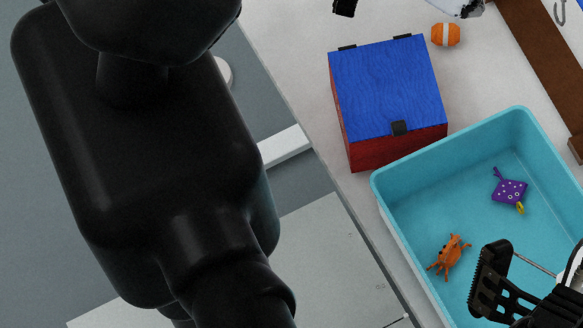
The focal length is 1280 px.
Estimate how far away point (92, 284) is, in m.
2.47
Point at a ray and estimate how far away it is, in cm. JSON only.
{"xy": [515, 190], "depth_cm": 167.5}
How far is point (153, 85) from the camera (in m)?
1.28
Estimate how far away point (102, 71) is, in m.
1.27
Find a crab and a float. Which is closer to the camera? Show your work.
Crab: at (445, 257), depth ≈ 161.1 cm
Float: at (451, 39), depth ≈ 177.6 cm
Compare the depths: 161.1 < 177.6
Closer to the camera: crab
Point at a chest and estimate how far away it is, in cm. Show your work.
Position in the image: (370, 97)
Endpoints: (337, 112), (438, 88)
Span in pixels = √((438 − 337)² + (112 − 88)²) = 104 px
Physical span ≈ 13.6 cm
Distance from the camera = focal length × physical span ÷ span in pixels = 1280 × 13.6 ÷ 104 = 167.4 cm
